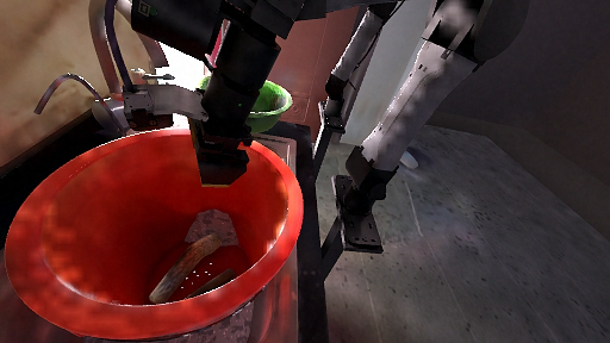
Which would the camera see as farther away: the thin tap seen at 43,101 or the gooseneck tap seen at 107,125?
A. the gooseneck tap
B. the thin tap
A
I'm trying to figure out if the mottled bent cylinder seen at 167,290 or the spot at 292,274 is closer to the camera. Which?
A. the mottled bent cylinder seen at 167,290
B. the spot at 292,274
B
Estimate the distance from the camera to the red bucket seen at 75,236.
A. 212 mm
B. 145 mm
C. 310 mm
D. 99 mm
C
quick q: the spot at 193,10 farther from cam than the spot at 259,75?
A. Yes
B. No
B
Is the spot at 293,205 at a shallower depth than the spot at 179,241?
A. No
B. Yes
B
